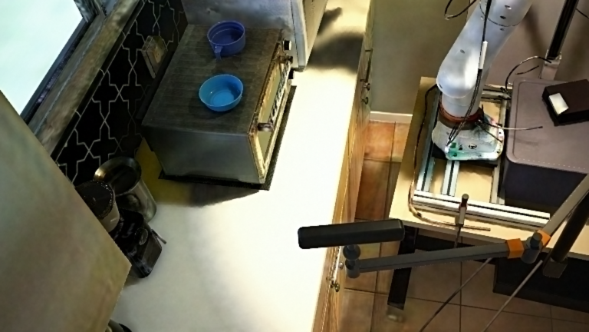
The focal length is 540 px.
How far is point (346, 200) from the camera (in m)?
1.920
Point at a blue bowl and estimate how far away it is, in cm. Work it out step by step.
Location: (221, 87)
Endpoints: (199, 92), (242, 92)
Apparent span = 242 - 199 = 43 px
Actual span: about 11.3 cm
Distance = focal length * actual span / apparent span = 540 * 11.3 / 43 = 141.9 cm
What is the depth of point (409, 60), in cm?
254.5
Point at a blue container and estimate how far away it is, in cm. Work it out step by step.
Location: (231, 34)
Endpoints: (211, 45), (244, 30)
Apparent span = sqrt((244 - 211)^2 + (45 - 30)^2) = 36 px
Actual span: about 10.7 cm
Distance = focal length * actual span / apparent span = 540 * 10.7 / 36 = 160.5 cm
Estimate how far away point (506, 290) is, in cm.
209.9
